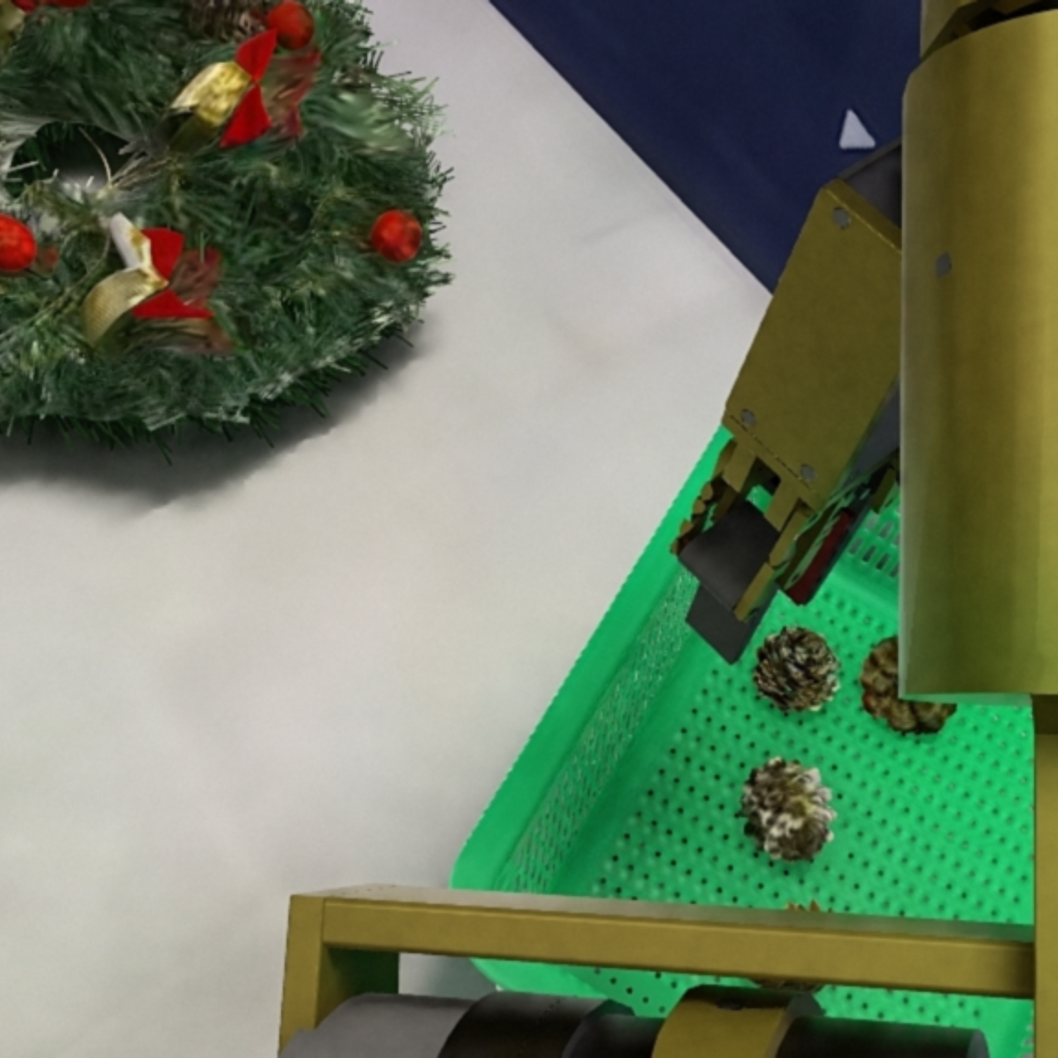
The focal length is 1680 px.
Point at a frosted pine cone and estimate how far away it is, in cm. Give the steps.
Location: (801, 832)
Endpoints: (780, 857), (795, 758)
Size in pixels = sqrt((795 - 780)**2 + (857 - 758)**2) = 100 px
True size ~ 4.3 cm
Depth = focal length * true size / size in pixels = 1680 * 4.3 / 100 = 72.2 cm
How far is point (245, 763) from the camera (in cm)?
67.6
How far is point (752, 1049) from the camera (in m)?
0.257
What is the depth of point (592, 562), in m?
0.774
